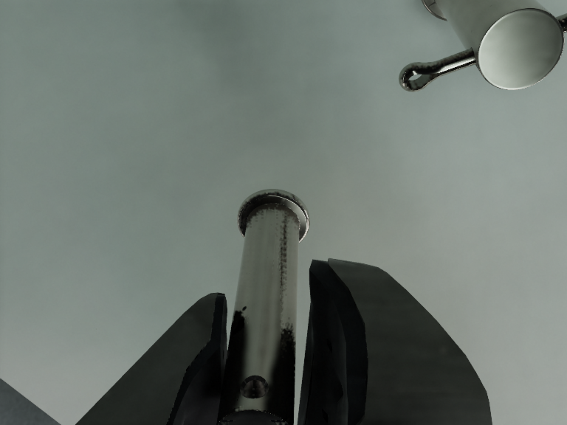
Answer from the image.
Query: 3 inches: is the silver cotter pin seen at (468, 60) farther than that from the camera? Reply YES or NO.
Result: YES
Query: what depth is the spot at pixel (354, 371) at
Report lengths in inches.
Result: It's 3.1 inches away.
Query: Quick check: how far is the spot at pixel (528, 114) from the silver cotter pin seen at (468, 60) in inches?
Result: Straight line: 3.4 inches.
